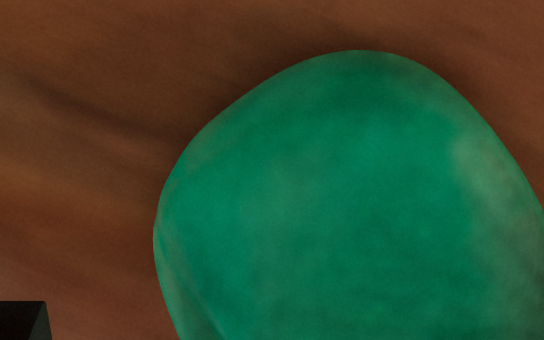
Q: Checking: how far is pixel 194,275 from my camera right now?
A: 12.5 cm.
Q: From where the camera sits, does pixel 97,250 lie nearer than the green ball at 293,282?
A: No.
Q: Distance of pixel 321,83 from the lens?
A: 12.3 cm.
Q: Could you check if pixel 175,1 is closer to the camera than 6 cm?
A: No.
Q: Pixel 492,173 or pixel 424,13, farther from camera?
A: Pixel 424,13.
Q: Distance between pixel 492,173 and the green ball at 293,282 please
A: 3.1 cm.
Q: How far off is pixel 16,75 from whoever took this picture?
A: 15.8 cm.
